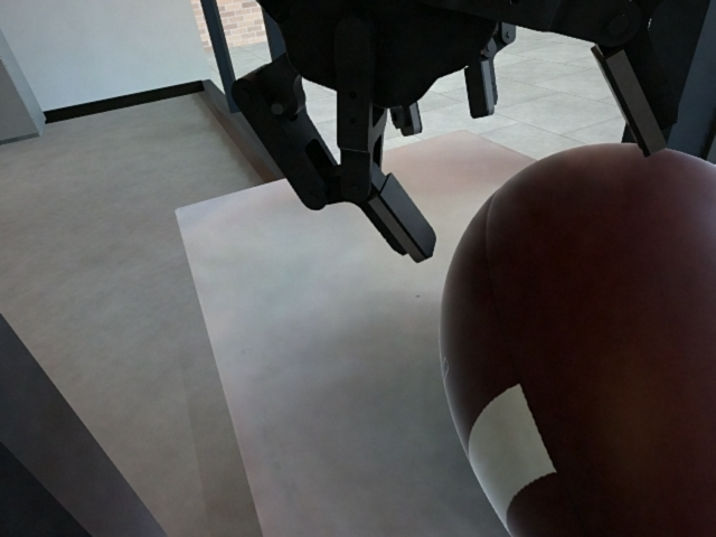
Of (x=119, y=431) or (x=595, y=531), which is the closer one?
(x=595, y=531)

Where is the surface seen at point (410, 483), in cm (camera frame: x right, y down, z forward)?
(2.7, 11.1, 23.1)

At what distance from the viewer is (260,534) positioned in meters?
0.927

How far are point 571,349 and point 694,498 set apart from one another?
0.141 feet

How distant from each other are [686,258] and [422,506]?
163 mm

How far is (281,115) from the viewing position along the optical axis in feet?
0.579

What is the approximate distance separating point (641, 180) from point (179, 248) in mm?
1955

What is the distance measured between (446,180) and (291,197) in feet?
0.589

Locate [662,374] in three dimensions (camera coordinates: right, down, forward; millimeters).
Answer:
(79, 27, 117)

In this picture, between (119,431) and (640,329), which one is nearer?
(640,329)

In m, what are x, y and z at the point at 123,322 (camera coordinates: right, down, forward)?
(-0.806, 0.187, 1.543)

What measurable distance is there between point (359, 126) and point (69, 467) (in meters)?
0.556

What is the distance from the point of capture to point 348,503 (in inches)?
8.88

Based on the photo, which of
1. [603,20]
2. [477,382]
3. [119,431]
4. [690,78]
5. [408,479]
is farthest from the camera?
[119,431]

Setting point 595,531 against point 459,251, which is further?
point 459,251

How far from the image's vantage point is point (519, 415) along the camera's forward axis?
5.35 inches

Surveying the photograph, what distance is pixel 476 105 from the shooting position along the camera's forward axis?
1.108 feet

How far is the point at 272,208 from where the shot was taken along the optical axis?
19.72 inches

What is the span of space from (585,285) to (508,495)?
6.9cm

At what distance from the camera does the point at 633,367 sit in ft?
0.394

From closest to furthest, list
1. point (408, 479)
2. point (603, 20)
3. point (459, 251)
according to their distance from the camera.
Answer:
1. point (603, 20)
2. point (459, 251)
3. point (408, 479)

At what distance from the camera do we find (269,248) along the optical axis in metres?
0.432

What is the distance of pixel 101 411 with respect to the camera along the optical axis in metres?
1.236
